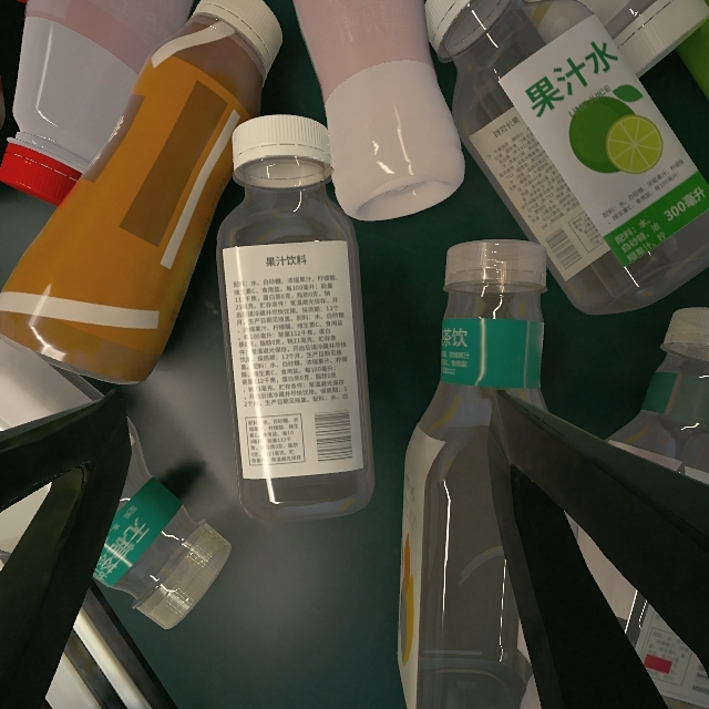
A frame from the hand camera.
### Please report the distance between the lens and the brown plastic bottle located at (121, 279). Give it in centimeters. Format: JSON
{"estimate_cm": 16.5}

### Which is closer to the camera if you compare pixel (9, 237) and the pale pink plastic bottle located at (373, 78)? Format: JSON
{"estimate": "pale pink plastic bottle located at (373, 78)"}

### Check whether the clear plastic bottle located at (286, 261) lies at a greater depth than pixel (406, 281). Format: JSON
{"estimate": false}

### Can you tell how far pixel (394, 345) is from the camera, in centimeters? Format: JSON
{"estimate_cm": 22.3}

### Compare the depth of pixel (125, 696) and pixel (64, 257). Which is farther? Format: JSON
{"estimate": "pixel (125, 696)"}

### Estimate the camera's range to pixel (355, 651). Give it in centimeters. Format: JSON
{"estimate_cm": 22.5}

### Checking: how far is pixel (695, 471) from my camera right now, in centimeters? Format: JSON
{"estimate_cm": 17.1}

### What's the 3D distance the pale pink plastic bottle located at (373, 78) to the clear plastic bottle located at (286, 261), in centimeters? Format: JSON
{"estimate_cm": 7.7}

